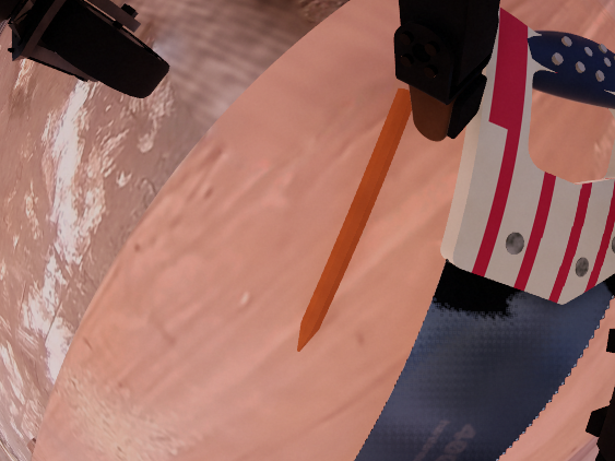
(1) I'd like the distance from the camera to the orange pencil at (346, 238). Use mm.
Solution: 140 millimeters.
(2) Distance from the orange pencil at (346, 238) to the hand saw at (508, 238) (mm)?
Solution: 74 millimeters.
(3) Are the camera and point (316, 347) separated by more than 260 millimeters? (Y/N)
Solution: N.
(4) Which lies at a shorter distance from the camera: point (568, 197) or point (421, 174)?
Solution: Point (568, 197).
(5) Camera distance of the hand saw at (508, 238) (mm)?
Solution: 96 millimeters.
(6) How far back from the lens is point (86, 404) (mm)?
Solution: 200 millimeters.
(7) Estimate the distance from the camera to point (560, 363). Use mm.
Solution: 101 millimeters.
(8) Point (299, 361) from point (421, 174), distance (mm)?
Solution: 122 millimeters.
